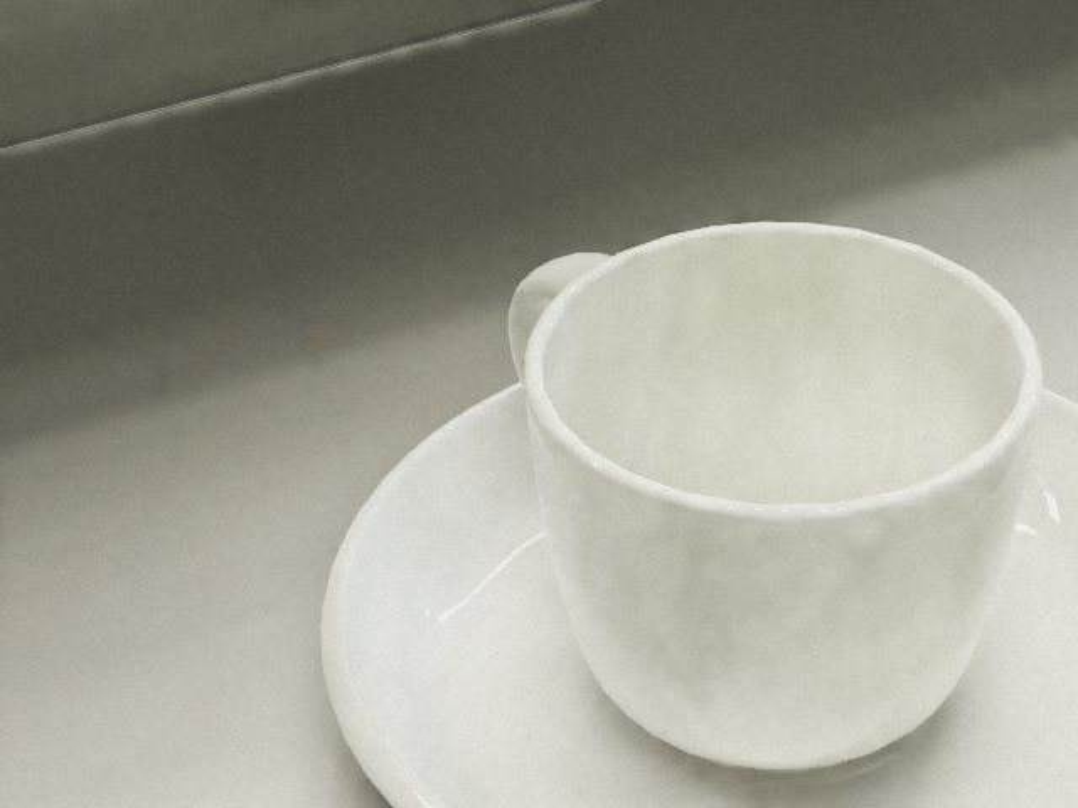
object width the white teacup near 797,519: 5.8 centimeters
